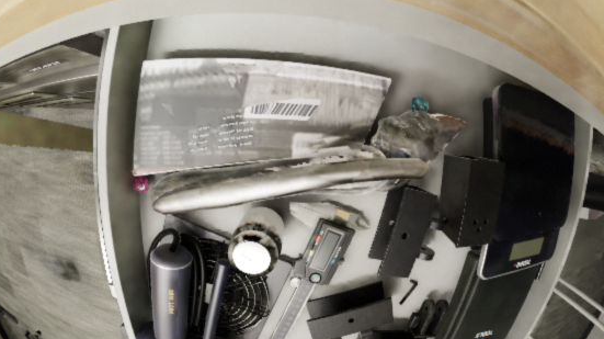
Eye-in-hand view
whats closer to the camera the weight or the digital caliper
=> The weight
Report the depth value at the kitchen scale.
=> About 16.1 cm
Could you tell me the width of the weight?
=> About 3.7 cm
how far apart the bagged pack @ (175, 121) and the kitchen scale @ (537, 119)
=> About 33.2 cm
